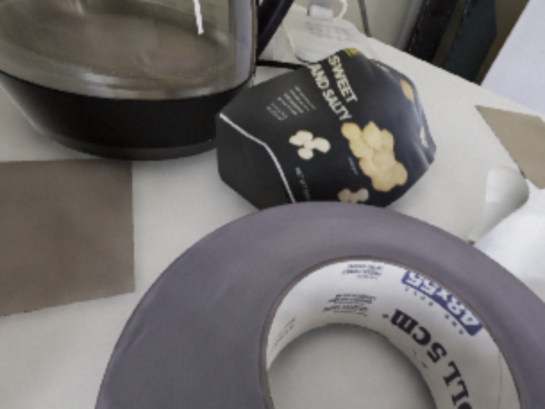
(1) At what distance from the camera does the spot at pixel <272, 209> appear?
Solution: Around 127 millimeters
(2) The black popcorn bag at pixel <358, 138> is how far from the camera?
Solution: Around 184 millimeters
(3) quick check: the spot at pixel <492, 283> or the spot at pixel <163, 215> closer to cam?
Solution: The spot at pixel <492, 283>
